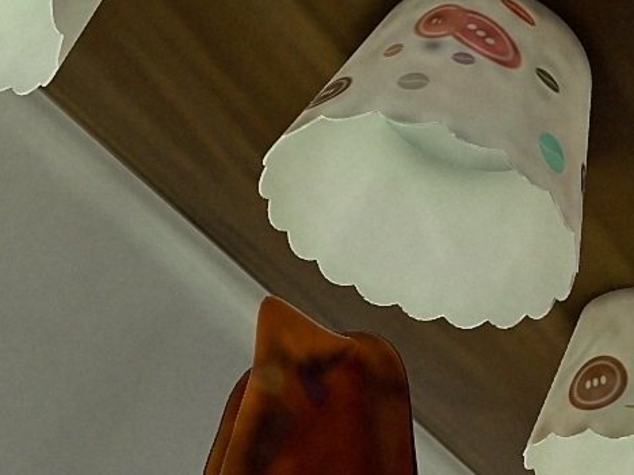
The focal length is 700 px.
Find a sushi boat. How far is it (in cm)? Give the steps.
Position in the image: (302, 432)
Edge pixels: (207, 460), (417, 460)
Span in the image = 417 - 207 = 210 px
Real span ≈ 3.0 cm
Depth = focal length * real span / span in the image = 700 * 3.0 / 210 = 10.0 cm
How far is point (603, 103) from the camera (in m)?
0.146
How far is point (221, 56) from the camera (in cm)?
18.0
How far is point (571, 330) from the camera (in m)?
0.217
